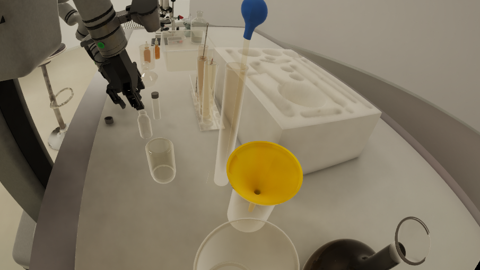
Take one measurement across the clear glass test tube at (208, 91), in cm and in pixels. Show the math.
Physical span ≈ 12.3 cm
Edge pixels: (207, 109), (211, 60)
Apparent span = √((211 - 207)² + (109 - 60)²) = 49 px
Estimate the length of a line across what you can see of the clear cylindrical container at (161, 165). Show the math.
Physical span ≈ 5.0 cm
Edge pixels: (148, 162), (174, 158)
Apparent span = √((174 - 148)² + (162 - 158)²) = 26 px
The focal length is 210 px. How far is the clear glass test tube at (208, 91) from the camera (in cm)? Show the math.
Depth = focal length × physical span / apparent span = 210 × 12.3 / 49 = 52.7 cm
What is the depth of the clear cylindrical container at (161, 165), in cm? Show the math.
Depth = focal length × physical span / apparent span = 210 × 5.0 / 26 = 40.4 cm
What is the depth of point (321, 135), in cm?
37.8
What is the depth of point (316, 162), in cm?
43.0
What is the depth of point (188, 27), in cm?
143.3
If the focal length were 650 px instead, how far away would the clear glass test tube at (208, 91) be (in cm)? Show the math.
Depth = focal length × physical span / apparent span = 650 × 12.3 / 49 = 163.2 cm
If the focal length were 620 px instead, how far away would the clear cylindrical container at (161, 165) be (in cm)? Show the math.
Depth = focal length × physical span / apparent span = 620 × 5.0 / 26 = 119.2 cm
